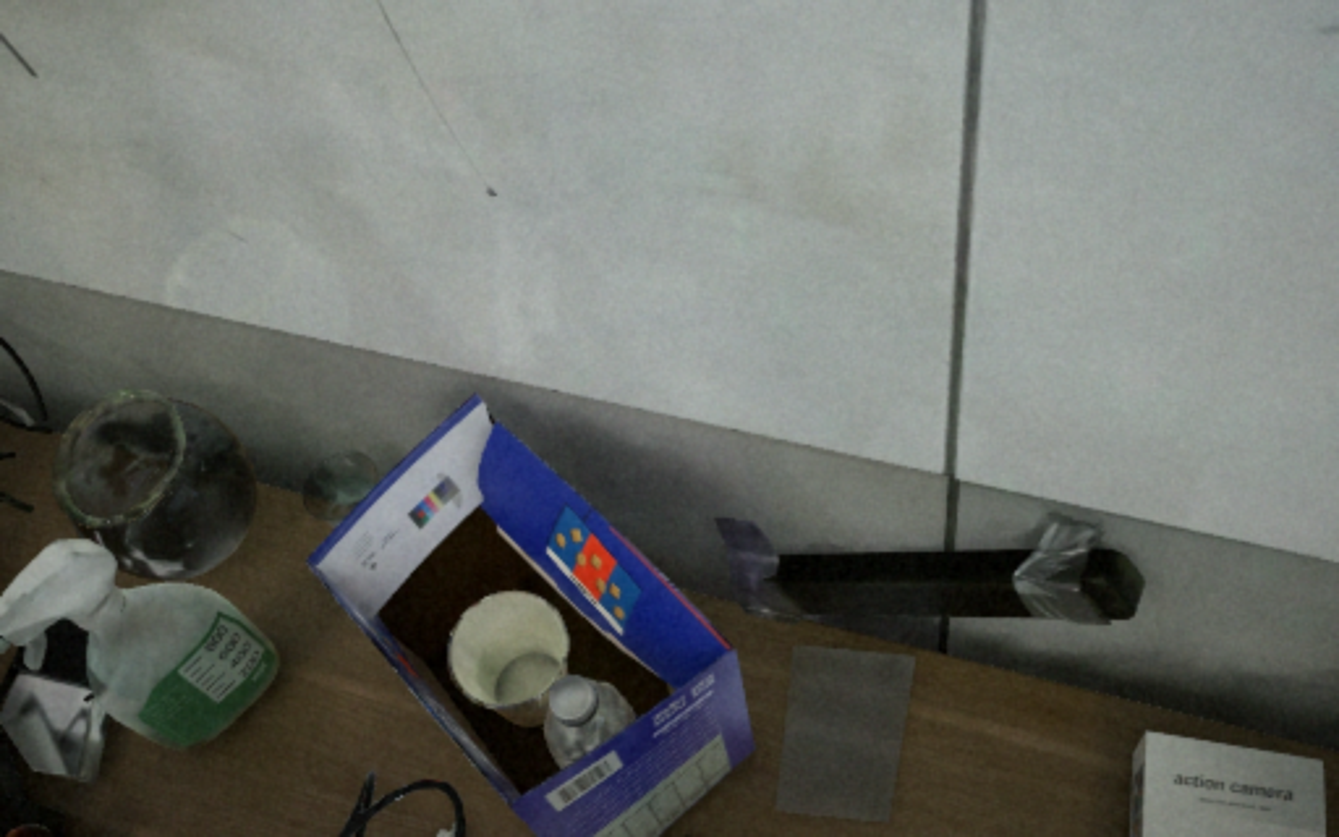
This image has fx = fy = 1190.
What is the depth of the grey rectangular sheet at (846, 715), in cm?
90.2
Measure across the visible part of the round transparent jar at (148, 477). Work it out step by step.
Physical size ≈ 17.2 cm
Endpoints: (76, 418), (236, 549)
Size in pixels = √((236 − 76)² + (549 − 418)²) = 207 px
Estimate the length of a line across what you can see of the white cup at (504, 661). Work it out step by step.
Physical size ≈ 8.8 cm
Endpoints: (483, 705), (538, 596)
Size in pixels = √((538 − 483)² + (705 − 596)²) = 122 px
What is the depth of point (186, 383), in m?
1.085
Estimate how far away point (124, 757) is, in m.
1.002
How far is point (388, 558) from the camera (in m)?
0.833
